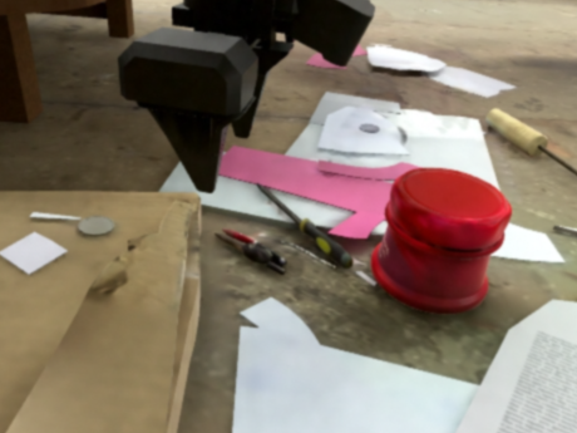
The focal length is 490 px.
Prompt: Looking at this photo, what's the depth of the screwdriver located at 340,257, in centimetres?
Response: About 39.8cm.

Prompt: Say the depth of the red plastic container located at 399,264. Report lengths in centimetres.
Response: About 36.8cm.

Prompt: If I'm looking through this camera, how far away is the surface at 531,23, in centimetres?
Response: About 143.6cm.

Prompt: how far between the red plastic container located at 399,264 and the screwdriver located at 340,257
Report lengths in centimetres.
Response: About 5.0cm.

